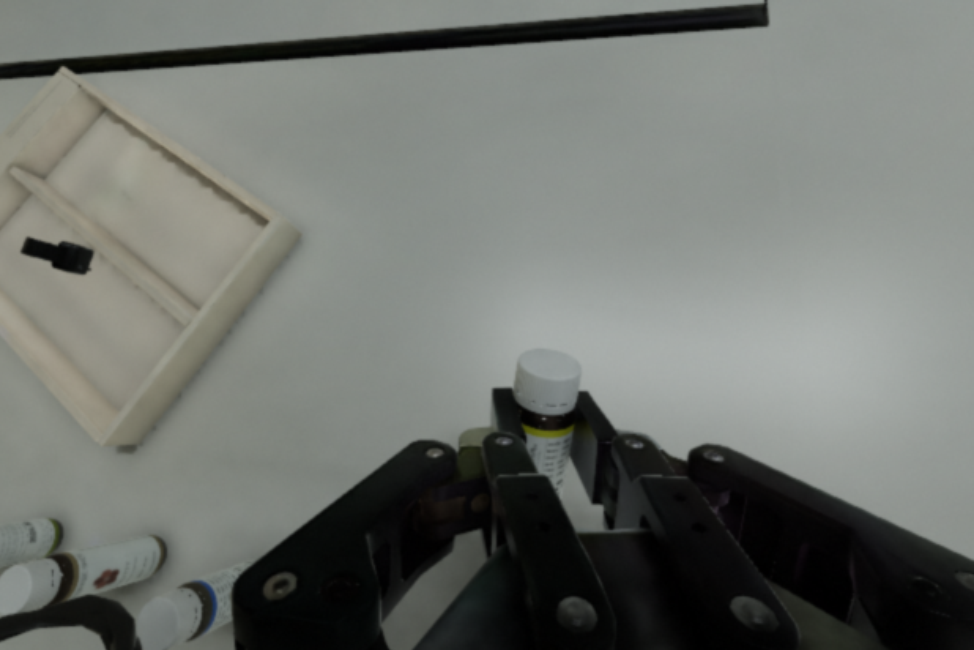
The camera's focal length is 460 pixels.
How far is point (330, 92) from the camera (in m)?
0.37
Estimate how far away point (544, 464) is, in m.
0.16
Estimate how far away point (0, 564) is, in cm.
27.2
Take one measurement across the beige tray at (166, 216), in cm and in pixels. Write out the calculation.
Physical size: about 18.4 cm
Opposite edges: (15, 351), (178, 143)
Size in the image = sqrt((178 - 15)^2 + (351 - 143)^2) = 264 px
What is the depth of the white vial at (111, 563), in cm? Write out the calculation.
Physical size: about 5.9 cm
Opposite edges: (61, 577), (166, 549)
Size in the image = sqrt((166 - 61)^2 + (577 - 549)^2) = 109 px
Distance = focal length * physical size / size in the image = 460 * 5.9 / 109 = 24.9 cm
